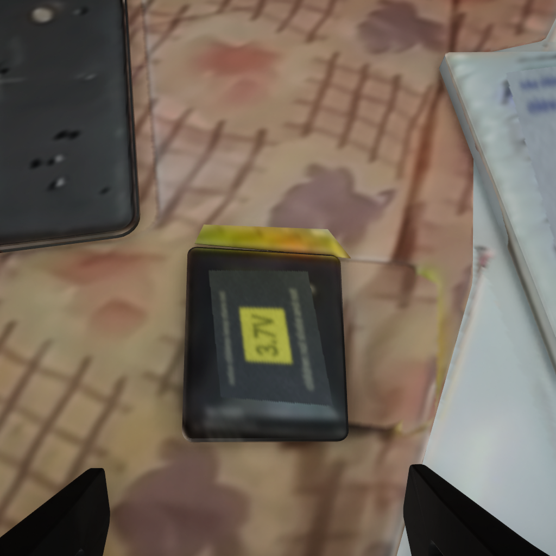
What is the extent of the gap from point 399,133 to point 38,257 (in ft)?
0.457

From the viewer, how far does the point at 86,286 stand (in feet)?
0.526

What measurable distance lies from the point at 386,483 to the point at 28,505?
0.099 meters

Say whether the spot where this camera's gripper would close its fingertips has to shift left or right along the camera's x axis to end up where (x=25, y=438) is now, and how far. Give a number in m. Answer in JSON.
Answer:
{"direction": "left", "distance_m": 0.068}

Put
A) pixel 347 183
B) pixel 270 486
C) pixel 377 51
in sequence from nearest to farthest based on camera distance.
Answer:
pixel 270 486 → pixel 347 183 → pixel 377 51

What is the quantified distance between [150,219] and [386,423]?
0.103 m

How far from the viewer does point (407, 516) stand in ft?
0.342

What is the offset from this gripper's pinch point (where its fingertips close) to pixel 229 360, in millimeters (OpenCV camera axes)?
(-10, -20, 44)

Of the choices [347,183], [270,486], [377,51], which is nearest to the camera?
[270,486]

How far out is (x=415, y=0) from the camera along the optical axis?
0.728ft

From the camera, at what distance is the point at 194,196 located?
17.6cm

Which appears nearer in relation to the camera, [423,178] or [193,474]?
[193,474]

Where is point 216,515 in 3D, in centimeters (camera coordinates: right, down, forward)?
(-1.7, 6.5, 13.5)

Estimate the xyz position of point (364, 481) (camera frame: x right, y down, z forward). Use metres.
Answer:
(0.025, 0.058, 0.140)

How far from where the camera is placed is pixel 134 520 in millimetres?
134

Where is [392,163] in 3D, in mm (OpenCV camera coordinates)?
(43, -43, 185)

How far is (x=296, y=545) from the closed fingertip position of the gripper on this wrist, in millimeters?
41

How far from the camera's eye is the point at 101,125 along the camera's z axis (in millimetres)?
185

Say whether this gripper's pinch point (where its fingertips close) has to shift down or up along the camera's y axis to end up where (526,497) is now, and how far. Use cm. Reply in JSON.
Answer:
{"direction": "down", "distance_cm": 1.8}

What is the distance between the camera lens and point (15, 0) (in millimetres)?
209

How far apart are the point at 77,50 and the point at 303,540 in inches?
7.77

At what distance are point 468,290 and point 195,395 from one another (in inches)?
3.78

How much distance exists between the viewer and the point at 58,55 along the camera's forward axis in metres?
0.198

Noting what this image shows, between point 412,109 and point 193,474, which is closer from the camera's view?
point 193,474

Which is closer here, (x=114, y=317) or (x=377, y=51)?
(x=114, y=317)

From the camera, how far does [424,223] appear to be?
17.5 cm
